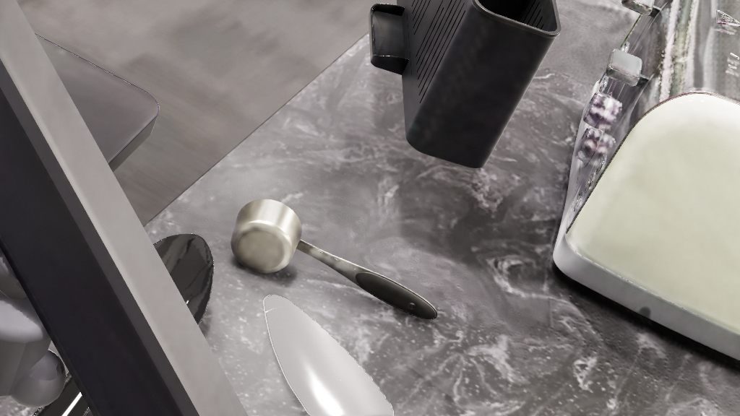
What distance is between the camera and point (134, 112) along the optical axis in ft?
4.983

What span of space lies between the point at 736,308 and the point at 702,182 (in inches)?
3.74

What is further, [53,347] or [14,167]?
[53,347]

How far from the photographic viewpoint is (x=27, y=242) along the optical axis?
556 mm

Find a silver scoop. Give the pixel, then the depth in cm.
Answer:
[280,233], 123.9 cm

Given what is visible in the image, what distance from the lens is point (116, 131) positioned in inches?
58.62

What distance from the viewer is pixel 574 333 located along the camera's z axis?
4.406 feet

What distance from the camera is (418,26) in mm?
1375

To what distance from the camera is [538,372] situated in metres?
1.290

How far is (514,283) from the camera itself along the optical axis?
4.474 feet

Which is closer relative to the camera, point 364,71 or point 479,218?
point 479,218

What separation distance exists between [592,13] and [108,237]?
1.249m

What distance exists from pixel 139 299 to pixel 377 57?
2.716 ft

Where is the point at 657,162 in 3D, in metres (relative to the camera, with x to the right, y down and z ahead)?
(0.190, -0.030, 1.323)

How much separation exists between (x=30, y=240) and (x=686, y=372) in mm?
864

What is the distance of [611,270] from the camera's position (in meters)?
1.365

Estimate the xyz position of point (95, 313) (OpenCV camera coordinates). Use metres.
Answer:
(-0.076, 0.029, 0.553)

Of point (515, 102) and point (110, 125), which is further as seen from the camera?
point (110, 125)
